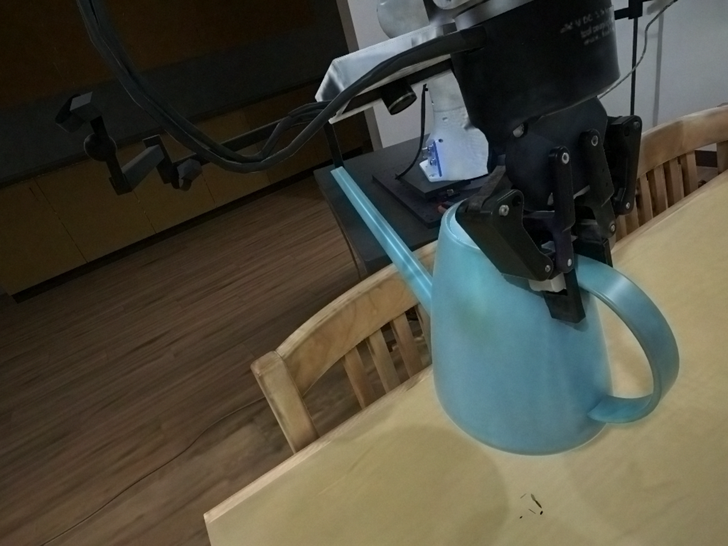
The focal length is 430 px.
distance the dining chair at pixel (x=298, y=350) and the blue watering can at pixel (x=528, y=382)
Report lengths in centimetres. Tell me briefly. 29.2 cm or so.
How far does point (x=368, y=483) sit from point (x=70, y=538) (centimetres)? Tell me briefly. Estimated: 149.0 cm.
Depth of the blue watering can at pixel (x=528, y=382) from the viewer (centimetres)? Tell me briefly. Around 29.4 cm.
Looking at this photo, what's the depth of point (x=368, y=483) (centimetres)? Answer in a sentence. It's about 44.8 cm away.
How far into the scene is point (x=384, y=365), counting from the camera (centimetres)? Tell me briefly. Roughly 61.1 cm.
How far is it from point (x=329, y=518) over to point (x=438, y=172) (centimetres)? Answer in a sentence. It comes to 73.7 cm.
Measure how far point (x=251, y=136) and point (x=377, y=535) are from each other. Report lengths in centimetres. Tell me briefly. 91.1 cm
